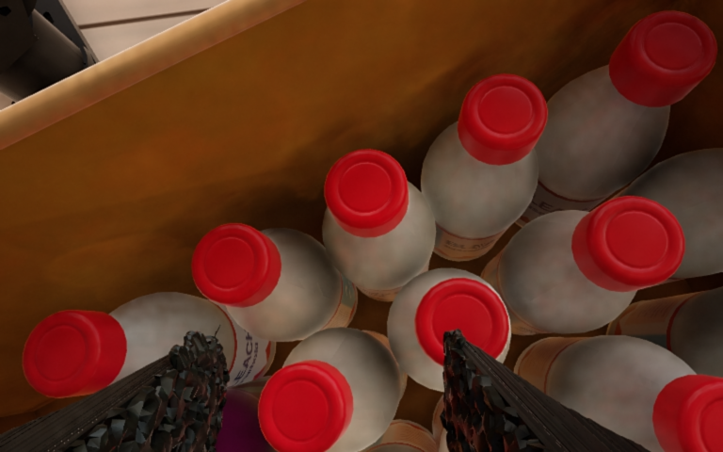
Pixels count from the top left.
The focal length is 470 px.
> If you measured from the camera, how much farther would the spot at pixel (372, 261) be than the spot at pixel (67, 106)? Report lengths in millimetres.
86
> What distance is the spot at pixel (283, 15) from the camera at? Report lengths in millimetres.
112
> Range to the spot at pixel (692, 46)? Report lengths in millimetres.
153
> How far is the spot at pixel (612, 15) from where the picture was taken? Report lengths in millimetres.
196
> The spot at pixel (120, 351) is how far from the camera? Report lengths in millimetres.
164
